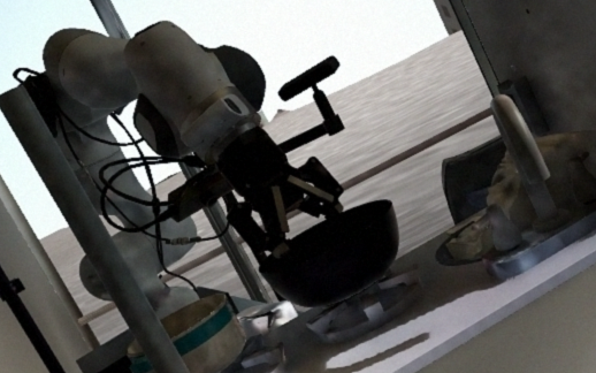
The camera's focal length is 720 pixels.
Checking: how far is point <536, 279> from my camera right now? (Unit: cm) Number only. 65.6
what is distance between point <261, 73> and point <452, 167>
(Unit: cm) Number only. 166.4
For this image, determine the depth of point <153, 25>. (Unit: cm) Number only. 86.6
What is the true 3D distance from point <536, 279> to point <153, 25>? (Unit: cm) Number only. 52.0
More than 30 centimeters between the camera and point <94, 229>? yes
